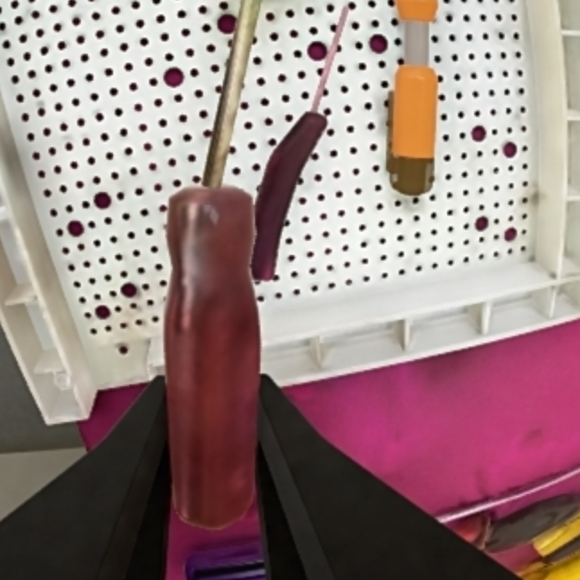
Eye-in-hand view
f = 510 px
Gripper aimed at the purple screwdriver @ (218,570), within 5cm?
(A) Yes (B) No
B
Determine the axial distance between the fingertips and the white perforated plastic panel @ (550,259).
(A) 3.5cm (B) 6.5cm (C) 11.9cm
A
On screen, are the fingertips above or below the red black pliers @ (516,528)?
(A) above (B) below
A
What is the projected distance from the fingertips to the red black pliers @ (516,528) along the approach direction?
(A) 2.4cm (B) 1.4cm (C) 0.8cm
A
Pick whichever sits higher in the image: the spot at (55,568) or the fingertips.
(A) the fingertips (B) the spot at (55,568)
A
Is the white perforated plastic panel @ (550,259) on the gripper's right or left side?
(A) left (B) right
B
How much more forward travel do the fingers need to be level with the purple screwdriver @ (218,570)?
2.0cm.
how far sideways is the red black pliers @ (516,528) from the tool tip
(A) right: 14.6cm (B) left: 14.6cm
A
